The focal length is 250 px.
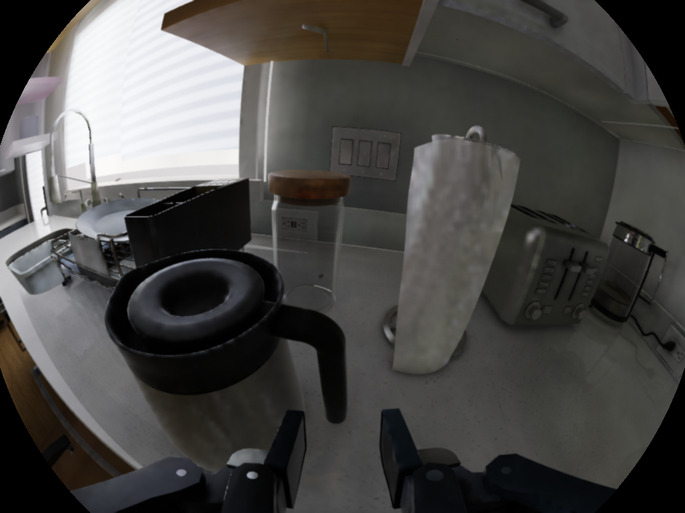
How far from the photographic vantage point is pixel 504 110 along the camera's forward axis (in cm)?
47.0

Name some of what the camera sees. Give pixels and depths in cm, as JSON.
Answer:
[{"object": "white paper towel roll", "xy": [445, 299], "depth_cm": 26.5}, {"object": "electric kettle", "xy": [617, 279], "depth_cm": 34.0}]

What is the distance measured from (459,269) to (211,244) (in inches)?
14.13

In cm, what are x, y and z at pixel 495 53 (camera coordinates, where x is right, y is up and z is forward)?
(31.9, 42.4, 32.3)

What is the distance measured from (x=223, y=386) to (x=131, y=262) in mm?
464

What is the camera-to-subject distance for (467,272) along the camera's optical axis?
0.25 m

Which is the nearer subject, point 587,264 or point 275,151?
point 587,264

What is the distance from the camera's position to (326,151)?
0.59 metres

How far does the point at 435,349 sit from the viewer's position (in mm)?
284

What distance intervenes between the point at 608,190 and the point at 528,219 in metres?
0.61

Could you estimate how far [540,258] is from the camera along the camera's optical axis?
31.9 cm

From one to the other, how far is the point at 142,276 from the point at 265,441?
16.6 cm

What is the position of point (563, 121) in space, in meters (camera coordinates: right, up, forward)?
(0.637, 0.390, 0.434)

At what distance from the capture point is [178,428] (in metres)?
0.11

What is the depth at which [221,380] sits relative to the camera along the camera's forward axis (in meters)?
0.11

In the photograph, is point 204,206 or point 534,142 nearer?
point 204,206

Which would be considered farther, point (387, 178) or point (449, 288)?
point (387, 178)

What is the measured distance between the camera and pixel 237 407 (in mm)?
123
